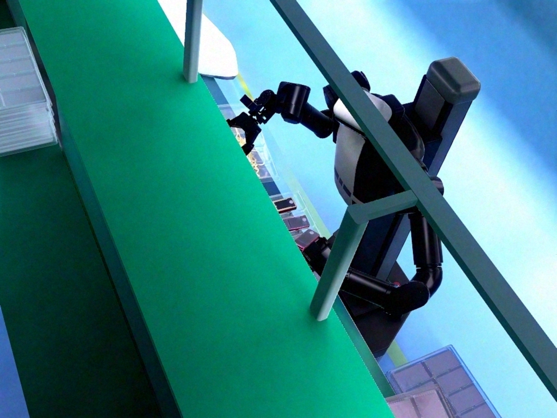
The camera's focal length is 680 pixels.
**Depth reading at the spot at pixel (250, 103)? (Unit: feet)**
The spot at pixel (250, 103) sits 7.5 ft from the camera.

**How far from the camera would you say the spot at pixel (23, 201) is? (Unit: feet)**
The scene depth at the spot at pixel (23, 201) is 8.1 ft.

**How much distance separates the camera from the spot at pixel (212, 278)? (Unit: feet)**
In camera coordinates, the spot at pixel (212, 278) has a depth of 5.9 ft.

**Looking at this photo, what's the depth of the spot at pixel (275, 103)? (Unit: feet)**
From the lens, the spot at pixel (275, 103) is about 7.8 ft away.

**From the viewpoint of this shot, is the spot at pixel (359, 283) under 10 ft away?**
Yes

**Find out if the spot at pixel (203, 144) is farther than 16 ft from the camera**
No

**What is the Euclidean distance between the spot at pixel (23, 201) and the spot at pixel (250, 103)? (Unit: feet)**
The 3D distance between the spot at pixel (23, 201) and the spot at pixel (250, 103) comes to 3.0 ft.

